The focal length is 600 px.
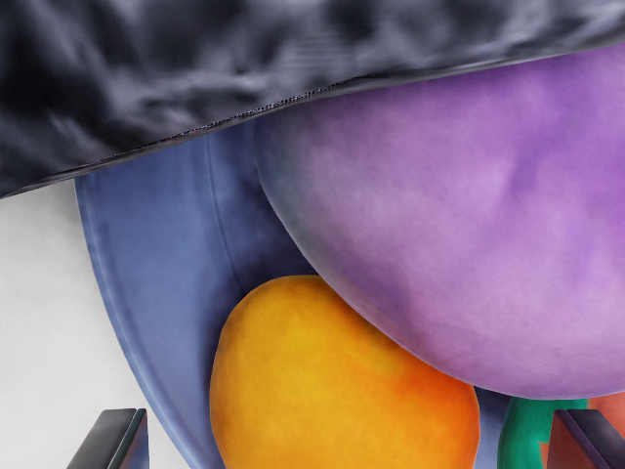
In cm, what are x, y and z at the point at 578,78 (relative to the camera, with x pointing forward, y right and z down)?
(7.2, 3.2, -1.9)

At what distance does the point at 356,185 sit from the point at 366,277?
0.01 metres

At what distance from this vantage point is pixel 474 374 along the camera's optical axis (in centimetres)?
8.7

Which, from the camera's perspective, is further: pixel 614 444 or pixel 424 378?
pixel 424 378

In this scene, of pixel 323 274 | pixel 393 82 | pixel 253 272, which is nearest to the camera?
pixel 393 82

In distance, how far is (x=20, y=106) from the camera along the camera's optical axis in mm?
66

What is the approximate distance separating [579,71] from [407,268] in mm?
31

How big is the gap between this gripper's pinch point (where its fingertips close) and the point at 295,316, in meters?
0.02

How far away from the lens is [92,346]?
0.499ft

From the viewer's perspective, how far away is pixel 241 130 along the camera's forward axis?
0.13 meters

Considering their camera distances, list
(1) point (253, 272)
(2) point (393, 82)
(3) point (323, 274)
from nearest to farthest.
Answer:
(2) point (393, 82)
(3) point (323, 274)
(1) point (253, 272)

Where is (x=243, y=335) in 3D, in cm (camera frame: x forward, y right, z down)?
(10.8, -1.2, 1.8)

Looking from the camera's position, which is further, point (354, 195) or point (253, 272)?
point (253, 272)

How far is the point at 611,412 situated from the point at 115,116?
0.10m

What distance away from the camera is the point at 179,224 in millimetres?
127

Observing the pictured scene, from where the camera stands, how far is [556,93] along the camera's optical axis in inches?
2.79

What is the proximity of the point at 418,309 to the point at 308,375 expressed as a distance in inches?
1.12

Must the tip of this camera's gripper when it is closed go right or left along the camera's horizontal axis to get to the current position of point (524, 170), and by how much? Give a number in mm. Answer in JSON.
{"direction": "right", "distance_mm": 18}

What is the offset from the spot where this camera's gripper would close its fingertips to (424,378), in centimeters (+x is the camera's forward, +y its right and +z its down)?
(0.3, 1.3, -0.8)

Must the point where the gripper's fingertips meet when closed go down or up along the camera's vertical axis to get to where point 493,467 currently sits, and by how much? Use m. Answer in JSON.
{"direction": "down", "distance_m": 0.026}

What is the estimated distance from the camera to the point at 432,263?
0.08 metres

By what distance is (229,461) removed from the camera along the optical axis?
10.9 centimetres

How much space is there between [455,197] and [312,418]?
48mm

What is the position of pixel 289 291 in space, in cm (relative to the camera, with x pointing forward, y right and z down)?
(10.9, -0.4, 1.0)

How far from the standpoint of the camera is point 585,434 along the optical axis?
0.09m
